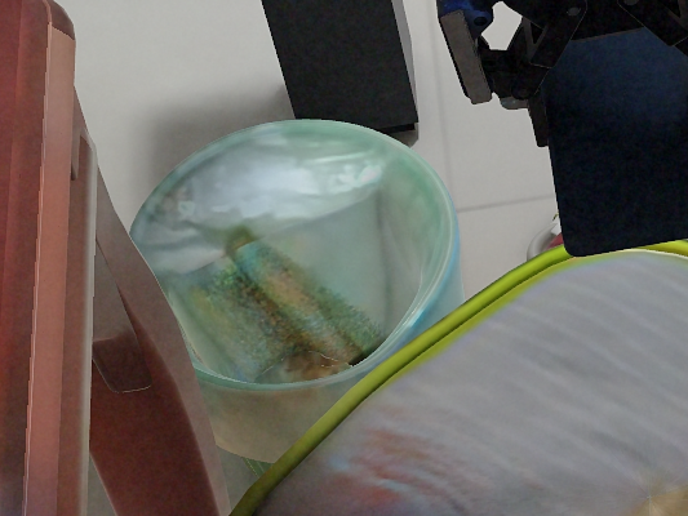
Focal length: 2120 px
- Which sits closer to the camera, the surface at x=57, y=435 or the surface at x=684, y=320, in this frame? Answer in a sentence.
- The surface at x=57, y=435 is nearer the lens.
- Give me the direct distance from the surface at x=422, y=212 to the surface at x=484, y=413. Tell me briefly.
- Roughly 0.4 m in a straight line.
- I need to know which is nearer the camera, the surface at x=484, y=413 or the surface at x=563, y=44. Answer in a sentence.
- The surface at x=563, y=44 is in front.
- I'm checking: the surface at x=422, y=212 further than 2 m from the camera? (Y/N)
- N
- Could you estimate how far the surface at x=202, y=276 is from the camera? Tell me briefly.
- Estimated at 1.6 m.
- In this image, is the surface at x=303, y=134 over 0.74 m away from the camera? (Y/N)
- Y
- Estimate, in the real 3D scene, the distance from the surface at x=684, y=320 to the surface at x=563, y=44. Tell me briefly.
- Close to 0.3 m.
